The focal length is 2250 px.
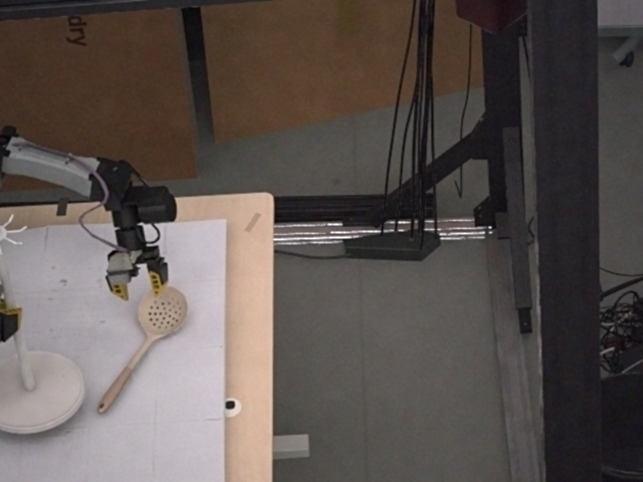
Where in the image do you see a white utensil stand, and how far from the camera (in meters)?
(35, 385), 4.337 meters

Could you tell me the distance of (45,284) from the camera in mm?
4645

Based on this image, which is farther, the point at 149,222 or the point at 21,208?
the point at 21,208

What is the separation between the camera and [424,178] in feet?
17.97

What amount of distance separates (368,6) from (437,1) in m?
0.19

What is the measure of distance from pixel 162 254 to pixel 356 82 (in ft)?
4.90

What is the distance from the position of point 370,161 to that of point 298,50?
13.68 inches

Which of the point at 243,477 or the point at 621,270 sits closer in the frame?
the point at 243,477

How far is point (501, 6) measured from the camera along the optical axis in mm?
2727

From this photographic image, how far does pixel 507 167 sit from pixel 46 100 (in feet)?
4.00

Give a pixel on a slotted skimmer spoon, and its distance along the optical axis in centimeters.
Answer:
(109,398), 435.7 centimeters

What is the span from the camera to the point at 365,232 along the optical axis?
18.727 feet

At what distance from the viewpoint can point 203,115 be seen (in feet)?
20.25

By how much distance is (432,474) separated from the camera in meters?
5.08

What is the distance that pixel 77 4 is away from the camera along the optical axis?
267.3 cm

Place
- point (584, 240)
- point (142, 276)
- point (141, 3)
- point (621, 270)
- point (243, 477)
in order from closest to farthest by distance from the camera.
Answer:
point (141, 3) → point (584, 240) → point (243, 477) → point (142, 276) → point (621, 270)

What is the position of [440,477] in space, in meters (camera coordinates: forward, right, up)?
(5.068, 0.268, -0.533)

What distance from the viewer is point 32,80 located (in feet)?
18.89

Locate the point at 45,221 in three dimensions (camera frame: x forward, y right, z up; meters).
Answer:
(4.830, -0.592, 0.042)
